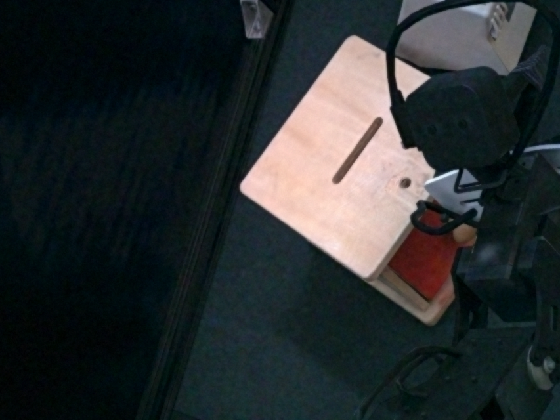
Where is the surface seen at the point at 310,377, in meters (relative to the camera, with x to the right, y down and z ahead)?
(0.024, 0.132, 1.180)

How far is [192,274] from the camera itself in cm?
125.8

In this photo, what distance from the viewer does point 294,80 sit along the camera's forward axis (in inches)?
51.55

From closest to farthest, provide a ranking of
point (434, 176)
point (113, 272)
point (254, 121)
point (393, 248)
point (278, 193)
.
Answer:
point (434, 176) → point (393, 248) → point (278, 193) → point (113, 272) → point (254, 121)

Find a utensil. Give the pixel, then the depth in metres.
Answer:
(497, 30), 1.113 metres

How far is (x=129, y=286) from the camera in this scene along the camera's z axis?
1216 mm

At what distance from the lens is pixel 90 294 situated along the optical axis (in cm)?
117.9

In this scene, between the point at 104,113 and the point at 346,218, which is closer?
the point at 346,218

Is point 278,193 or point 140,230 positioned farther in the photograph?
point 140,230

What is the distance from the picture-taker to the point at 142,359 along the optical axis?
1.244 metres

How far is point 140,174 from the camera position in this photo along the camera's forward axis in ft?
4.000

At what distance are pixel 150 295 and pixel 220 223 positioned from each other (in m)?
0.093

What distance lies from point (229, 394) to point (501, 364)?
480 millimetres

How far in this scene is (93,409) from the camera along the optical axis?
3.906ft

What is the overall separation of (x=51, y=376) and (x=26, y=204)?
0.451 feet

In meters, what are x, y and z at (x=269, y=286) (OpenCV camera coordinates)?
(-0.009, 0.063, 1.235)

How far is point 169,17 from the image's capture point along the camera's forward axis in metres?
1.236

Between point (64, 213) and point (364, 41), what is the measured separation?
26.5 cm
